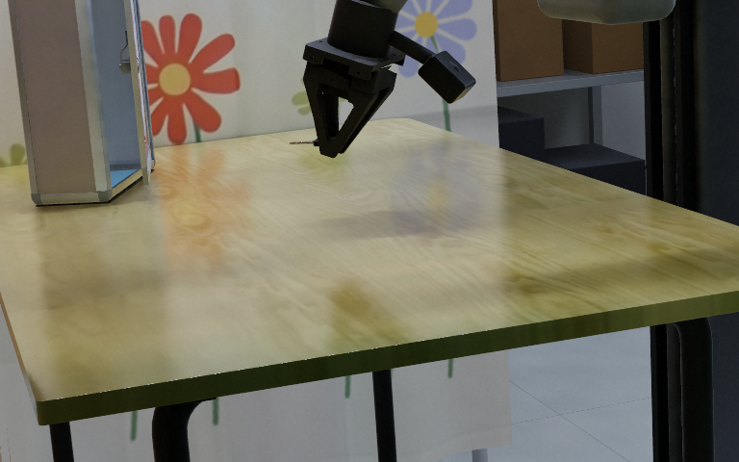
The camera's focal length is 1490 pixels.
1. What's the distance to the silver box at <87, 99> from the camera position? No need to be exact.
I'd say 5 ft.
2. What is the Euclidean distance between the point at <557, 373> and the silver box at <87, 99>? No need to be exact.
It's about 6 ft.
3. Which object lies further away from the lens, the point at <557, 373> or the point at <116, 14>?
It's the point at <557, 373>.
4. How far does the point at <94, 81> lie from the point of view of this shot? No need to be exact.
The camera is 5 ft from the point at <94, 81>.
